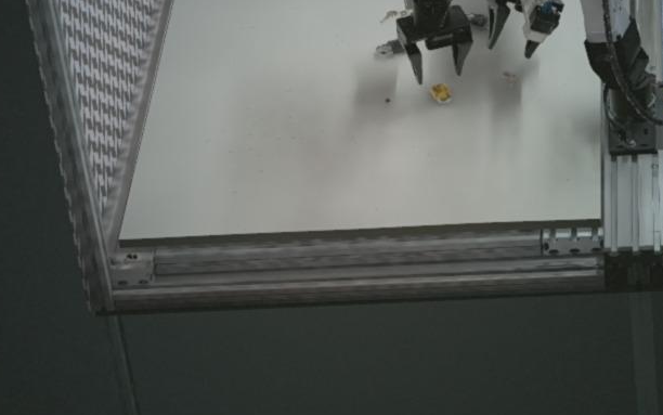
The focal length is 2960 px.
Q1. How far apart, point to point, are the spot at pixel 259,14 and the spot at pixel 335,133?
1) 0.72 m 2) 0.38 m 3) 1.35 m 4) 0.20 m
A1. 2) 0.38 m

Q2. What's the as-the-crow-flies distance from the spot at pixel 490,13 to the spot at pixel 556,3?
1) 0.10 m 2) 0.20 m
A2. 1) 0.10 m

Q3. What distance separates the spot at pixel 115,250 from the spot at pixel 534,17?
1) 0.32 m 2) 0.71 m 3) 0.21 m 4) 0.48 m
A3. 2) 0.71 m

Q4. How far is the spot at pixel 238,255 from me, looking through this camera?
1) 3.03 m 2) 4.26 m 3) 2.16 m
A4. 2) 4.26 m

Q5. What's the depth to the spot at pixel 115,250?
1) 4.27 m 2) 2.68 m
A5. 1) 4.27 m

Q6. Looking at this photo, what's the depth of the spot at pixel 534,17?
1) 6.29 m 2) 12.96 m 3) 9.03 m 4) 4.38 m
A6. 4) 4.38 m

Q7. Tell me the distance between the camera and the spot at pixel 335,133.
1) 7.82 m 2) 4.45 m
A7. 2) 4.45 m

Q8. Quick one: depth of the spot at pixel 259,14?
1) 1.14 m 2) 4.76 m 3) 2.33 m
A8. 2) 4.76 m

